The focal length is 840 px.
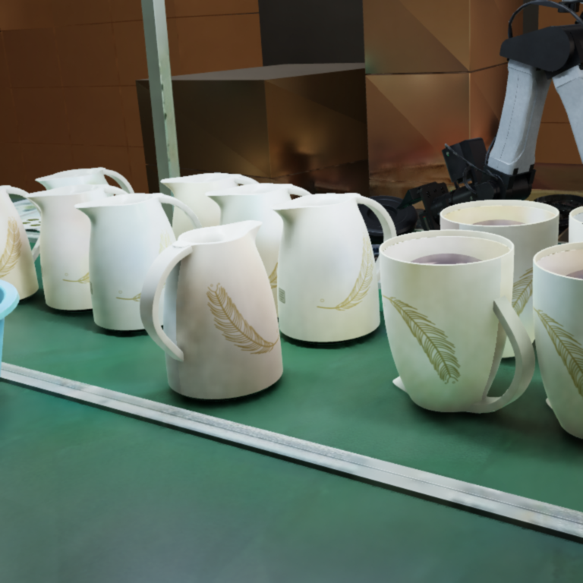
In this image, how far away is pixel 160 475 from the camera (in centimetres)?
86.8

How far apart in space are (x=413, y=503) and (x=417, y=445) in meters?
0.122

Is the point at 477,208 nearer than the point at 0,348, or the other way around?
the point at 0,348

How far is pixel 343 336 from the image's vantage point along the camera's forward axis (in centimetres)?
117.7

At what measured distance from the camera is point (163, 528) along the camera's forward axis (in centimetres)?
77.6

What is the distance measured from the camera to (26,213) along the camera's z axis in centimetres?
215.3

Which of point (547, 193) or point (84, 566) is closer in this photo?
point (84, 566)

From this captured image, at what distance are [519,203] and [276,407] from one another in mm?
441

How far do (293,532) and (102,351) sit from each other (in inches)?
22.31

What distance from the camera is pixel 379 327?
1248 millimetres

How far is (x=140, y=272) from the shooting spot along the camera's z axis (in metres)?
1.256

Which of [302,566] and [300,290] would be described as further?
[300,290]

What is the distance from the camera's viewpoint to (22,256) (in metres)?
1.461

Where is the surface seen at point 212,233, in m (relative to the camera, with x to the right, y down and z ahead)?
(-0.101, -0.074, 1.070)

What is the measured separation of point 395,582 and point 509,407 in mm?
354

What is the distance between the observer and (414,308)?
0.911 metres

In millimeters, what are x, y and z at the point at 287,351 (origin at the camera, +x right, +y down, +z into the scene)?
(-6, 84, 1184)
